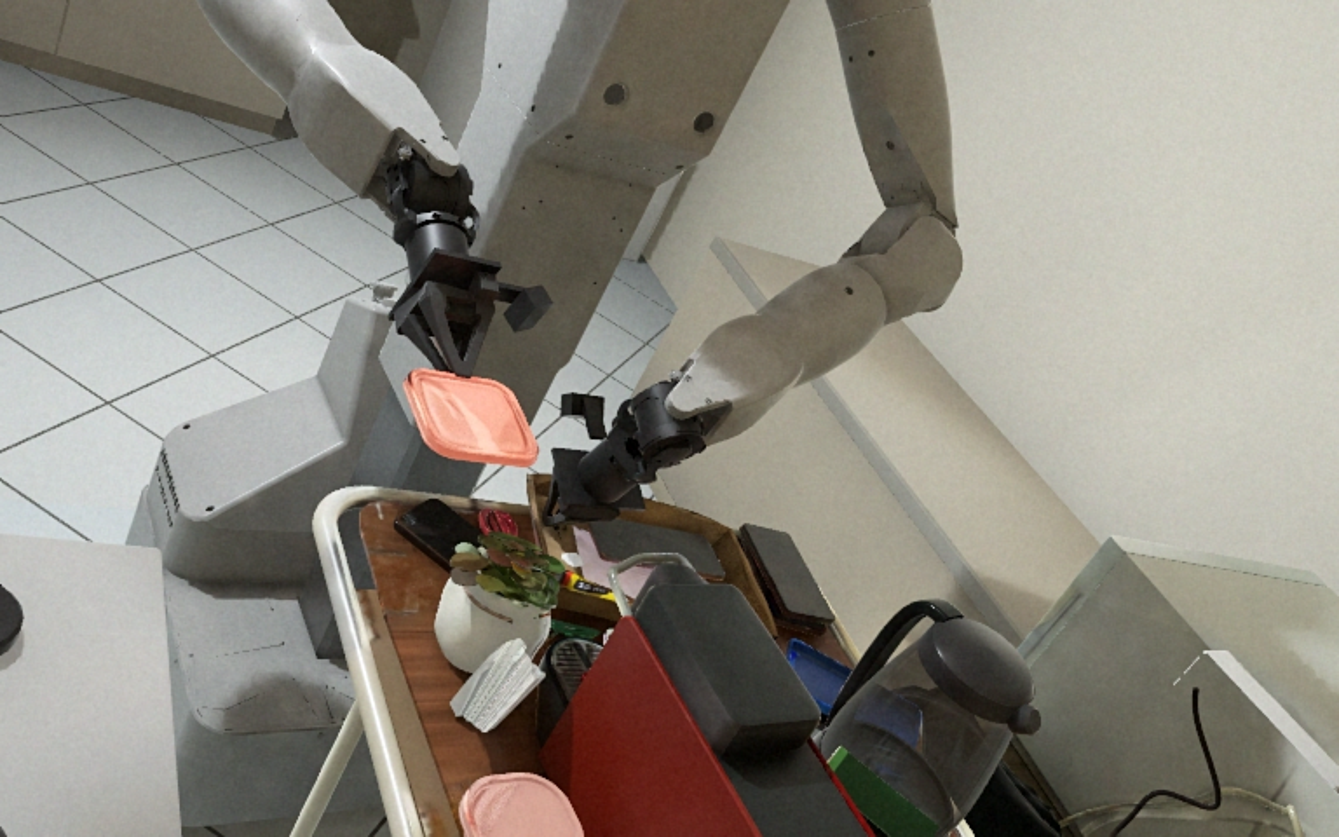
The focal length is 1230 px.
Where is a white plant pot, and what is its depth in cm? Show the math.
Location: (494, 614)
Endpoints: (443, 591), (550, 619)
Apparent span = √((550 − 443)² + (619 − 591)²) = 111 px
Physical span ≈ 10.2 cm
Depth = focal length × physical span ÷ apparent span = 1230 × 10.2 ÷ 111 = 113.0 cm
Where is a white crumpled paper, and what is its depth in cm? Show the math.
Location: (508, 684)
Endpoints: (465, 718), (527, 655)
Apparent span = √((527 − 465)² + (718 − 655)²) = 88 px
Physical span ≈ 8.0 cm
Depth = focal length × physical span ÷ apparent span = 1230 × 8.0 ÷ 88 = 111.8 cm
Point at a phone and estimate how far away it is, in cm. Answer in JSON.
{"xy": [806, 597], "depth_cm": 144.4}
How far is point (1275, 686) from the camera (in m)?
1.463
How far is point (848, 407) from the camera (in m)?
2.449
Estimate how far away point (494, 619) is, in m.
1.092
